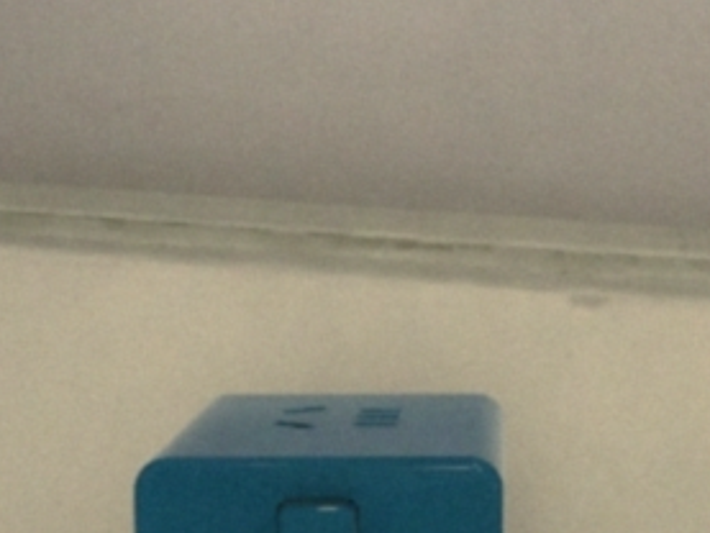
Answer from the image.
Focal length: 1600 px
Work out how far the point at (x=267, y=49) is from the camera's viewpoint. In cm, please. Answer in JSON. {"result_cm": 41.3}
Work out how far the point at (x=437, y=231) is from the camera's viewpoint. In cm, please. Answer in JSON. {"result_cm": 43.4}
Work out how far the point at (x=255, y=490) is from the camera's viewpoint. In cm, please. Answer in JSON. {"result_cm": 26.2}
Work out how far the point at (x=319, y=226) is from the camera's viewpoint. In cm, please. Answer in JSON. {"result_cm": 43.8}
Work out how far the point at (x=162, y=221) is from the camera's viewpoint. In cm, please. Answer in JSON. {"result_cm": 44.5}
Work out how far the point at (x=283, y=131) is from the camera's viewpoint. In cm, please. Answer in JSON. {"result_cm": 43.6}
